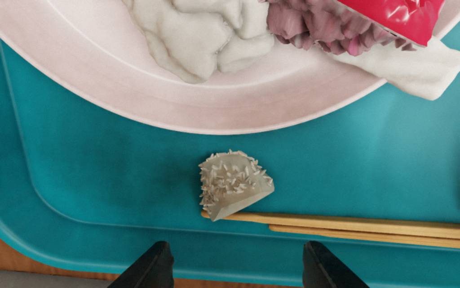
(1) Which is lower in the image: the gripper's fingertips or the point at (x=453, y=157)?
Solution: In the image, the gripper's fingertips appear lower than the point at (x=453, y=157).
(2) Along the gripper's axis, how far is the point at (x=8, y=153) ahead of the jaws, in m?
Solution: I'd say 0.049 m.
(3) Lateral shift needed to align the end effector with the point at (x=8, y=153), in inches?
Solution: About 4.1 in to the left, I think.
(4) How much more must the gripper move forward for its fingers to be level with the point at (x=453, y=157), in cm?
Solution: 5.9 cm more.
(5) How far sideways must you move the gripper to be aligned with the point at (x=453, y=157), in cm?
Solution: Estimate: 10.4 cm to the right.
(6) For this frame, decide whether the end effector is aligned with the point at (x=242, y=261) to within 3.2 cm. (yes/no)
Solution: No.
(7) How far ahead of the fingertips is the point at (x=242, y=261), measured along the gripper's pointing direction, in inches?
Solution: Close to 1.8 in.
